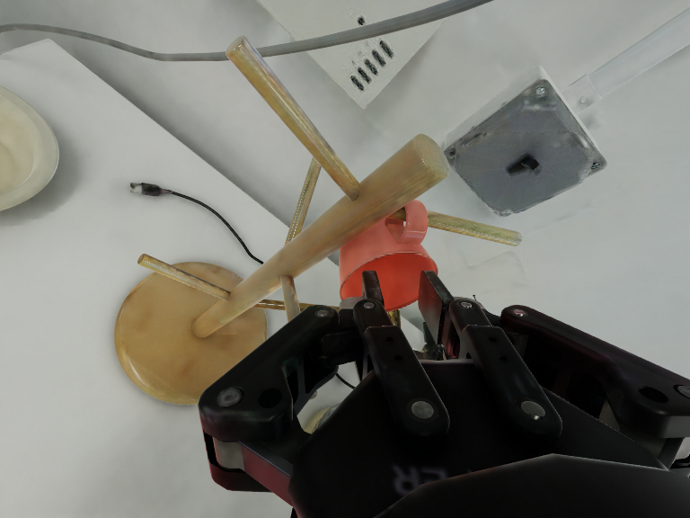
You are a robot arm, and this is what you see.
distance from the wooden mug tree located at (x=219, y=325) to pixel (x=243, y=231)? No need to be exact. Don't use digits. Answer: Eighteen centimetres.
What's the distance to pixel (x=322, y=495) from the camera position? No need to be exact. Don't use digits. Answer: Six centimetres.
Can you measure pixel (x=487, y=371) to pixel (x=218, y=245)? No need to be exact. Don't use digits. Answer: Forty-one centimetres.
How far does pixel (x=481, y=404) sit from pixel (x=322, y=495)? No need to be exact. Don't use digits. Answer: Five centimetres.
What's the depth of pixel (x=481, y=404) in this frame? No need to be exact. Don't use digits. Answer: Eight centimetres.
